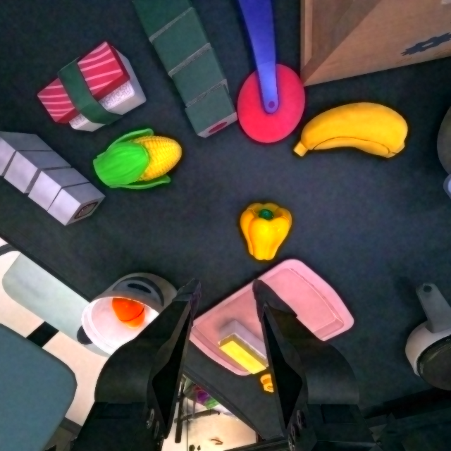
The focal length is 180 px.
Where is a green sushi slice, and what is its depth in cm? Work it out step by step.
Position in the image: (190, 34)
Opposite edges: (160, 59), (203, 26)
Size in the image = sqrt((203 - 160)^2 + (59 - 26)^2) = 54 px
Real size: about 3.6 cm
Depth = focal length * real size / size in the image = 180 * 3.6 / 54 = 12.0 cm
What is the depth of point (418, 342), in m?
0.231
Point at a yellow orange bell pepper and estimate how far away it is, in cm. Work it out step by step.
Position in the image: (257, 236)
Opposite edges: (241, 226), (281, 242)
Size in the image = sqrt((281 - 241)^2 + (242 - 226)^2) = 43 px
Real size: about 4.3 cm
Depth = focal length * real size / size in the image = 180 * 4.3 / 43 = 18.0 cm
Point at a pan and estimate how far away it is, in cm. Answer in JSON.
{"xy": [437, 318], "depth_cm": 20.3}
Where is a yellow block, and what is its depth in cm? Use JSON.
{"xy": [250, 361], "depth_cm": 25.6}
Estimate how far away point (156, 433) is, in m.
0.071
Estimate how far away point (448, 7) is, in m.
0.079
